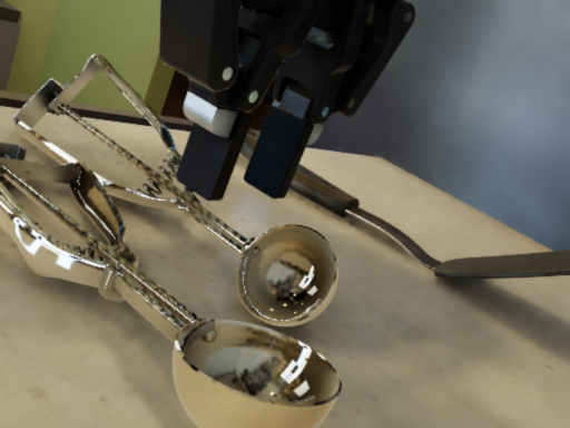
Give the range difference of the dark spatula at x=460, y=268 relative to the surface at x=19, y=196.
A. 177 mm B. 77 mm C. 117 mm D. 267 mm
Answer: C. 117 mm
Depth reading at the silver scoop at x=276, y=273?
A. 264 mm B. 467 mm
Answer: A. 264 mm
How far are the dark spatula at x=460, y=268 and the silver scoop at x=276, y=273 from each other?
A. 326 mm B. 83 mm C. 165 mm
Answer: C. 165 mm
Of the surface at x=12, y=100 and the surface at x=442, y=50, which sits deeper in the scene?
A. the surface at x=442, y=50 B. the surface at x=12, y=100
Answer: A. the surface at x=442, y=50
